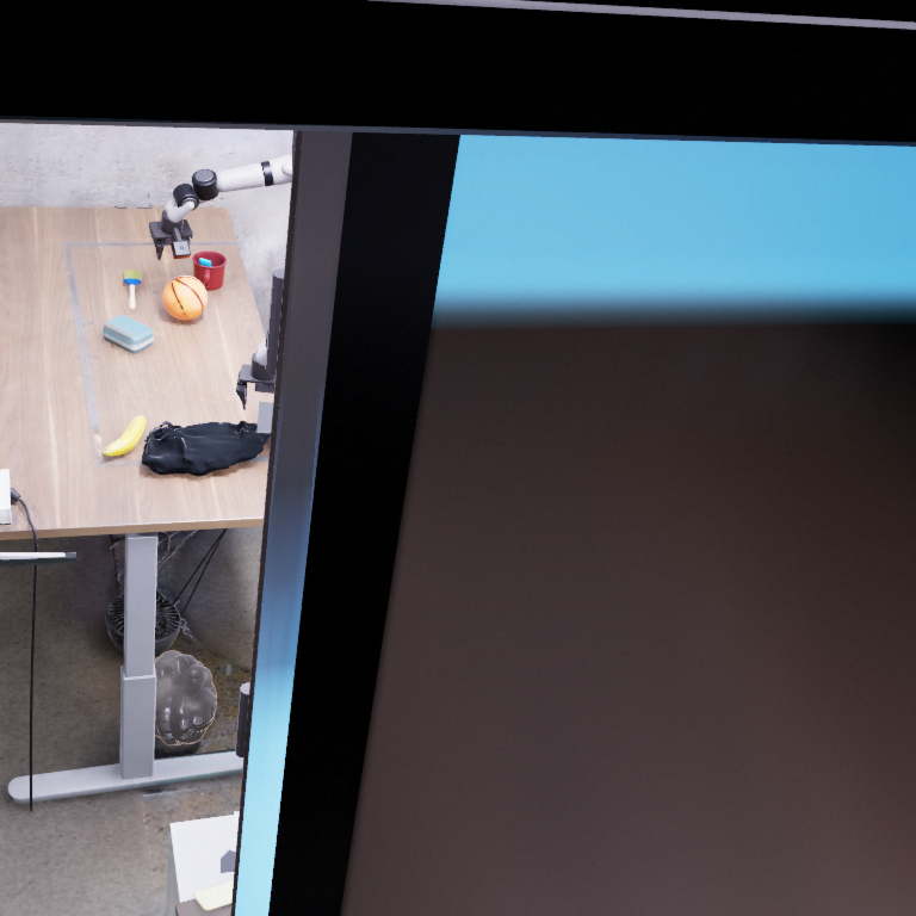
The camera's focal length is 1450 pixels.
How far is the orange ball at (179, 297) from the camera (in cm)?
373.8
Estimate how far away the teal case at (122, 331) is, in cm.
361.1
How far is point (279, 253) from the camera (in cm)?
453.1
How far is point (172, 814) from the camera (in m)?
3.622
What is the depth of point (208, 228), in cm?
427.5
